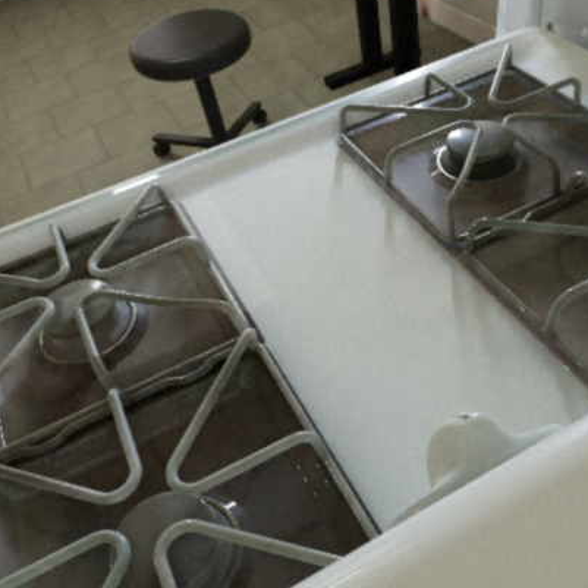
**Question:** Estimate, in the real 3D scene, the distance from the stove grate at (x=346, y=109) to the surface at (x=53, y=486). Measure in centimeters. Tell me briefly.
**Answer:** About 43.3 cm apart.

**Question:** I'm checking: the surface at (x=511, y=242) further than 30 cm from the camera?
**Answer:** Yes

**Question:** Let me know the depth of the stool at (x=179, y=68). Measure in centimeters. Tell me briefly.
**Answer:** The depth is 187.0 cm.

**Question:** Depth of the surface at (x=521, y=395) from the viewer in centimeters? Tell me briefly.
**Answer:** Estimated at 40.6 cm.

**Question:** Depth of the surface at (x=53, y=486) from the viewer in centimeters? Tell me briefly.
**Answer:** Depth: 38.1 cm.

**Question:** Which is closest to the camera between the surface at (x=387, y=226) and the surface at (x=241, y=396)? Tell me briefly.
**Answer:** The surface at (x=241, y=396), by the look of it.

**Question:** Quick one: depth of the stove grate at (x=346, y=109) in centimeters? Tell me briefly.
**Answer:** Roughly 63.3 cm.

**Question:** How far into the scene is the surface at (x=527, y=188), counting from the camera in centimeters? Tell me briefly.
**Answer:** Approximately 58.5 cm.

